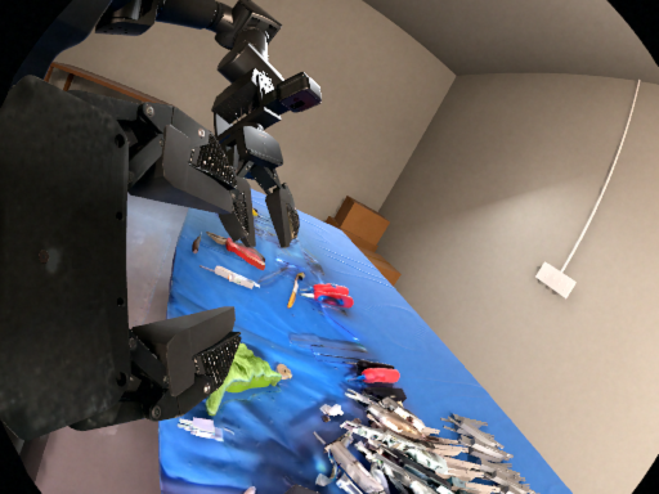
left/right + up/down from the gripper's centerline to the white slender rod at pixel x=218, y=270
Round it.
Shift it 21 cm left and 2 cm down.
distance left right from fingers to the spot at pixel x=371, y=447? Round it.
Looks like 10 cm right.
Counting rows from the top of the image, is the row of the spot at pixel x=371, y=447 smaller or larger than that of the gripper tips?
The row number is larger for the spot at pixel x=371, y=447.
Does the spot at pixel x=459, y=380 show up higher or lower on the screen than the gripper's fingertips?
In the image, the spot at pixel x=459, y=380 appears lower than the gripper's fingertips.
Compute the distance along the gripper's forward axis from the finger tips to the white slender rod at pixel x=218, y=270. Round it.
Around 34 cm forward.
